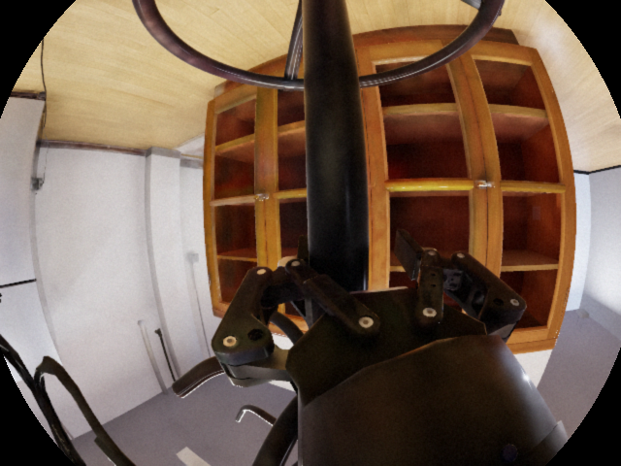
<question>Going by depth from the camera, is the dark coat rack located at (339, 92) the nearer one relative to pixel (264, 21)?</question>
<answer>yes</answer>
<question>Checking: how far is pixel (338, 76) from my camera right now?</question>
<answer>Its depth is about 114 mm.</answer>
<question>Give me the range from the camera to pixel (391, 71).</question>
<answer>Pixel (391, 71) sits about 234 mm away.</answer>
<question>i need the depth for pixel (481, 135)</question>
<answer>Roughly 597 mm from the viewpoint.</answer>
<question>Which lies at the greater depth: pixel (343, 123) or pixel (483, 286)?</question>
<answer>It's pixel (343, 123).</answer>
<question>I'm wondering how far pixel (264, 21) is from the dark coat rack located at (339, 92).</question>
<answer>roughly 1021 mm</answer>
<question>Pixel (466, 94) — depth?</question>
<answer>Maybe 599 mm.</answer>
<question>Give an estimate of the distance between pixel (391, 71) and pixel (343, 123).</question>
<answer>Looks like 210 mm.</answer>
